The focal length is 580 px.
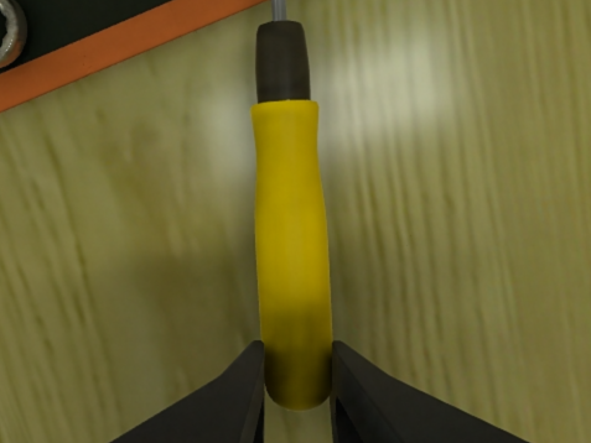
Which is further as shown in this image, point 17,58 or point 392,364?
point 392,364

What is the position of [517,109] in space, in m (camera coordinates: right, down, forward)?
(0.067, -0.034, 0.180)

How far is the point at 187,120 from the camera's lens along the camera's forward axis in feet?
0.578

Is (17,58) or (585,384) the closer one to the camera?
(17,58)

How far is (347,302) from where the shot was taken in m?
0.190

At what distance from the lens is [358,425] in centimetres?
10.6

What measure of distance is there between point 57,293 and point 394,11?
13.6cm

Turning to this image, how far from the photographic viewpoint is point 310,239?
0.435ft

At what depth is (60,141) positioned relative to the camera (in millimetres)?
176

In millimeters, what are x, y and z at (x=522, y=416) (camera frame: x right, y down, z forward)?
(76, 66, 200)

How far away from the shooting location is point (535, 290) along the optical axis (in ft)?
0.629

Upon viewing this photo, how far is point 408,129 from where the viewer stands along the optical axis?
180 millimetres

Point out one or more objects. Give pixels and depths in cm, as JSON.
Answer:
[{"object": "yellow screwdriver", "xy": [295, 258], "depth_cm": 13.2}]

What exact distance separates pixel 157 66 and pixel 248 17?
0.030m

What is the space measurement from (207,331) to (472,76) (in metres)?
0.115

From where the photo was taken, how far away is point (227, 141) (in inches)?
7.01

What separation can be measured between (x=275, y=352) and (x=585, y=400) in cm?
12.4

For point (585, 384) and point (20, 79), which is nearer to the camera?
point (20, 79)
